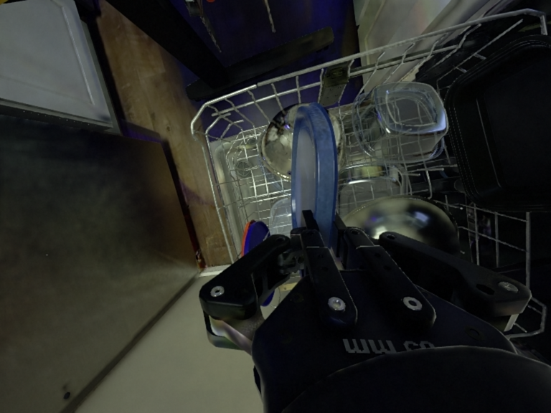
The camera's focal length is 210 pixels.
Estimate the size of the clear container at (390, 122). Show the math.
True span ≈ 16.1 cm
Edges: (395, 81), (404, 163)
Span in pixels = √((404 − 395)² + (163 − 81)²) = 82 px
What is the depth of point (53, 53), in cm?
79.9
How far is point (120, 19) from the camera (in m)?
1.016
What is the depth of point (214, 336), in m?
0.085
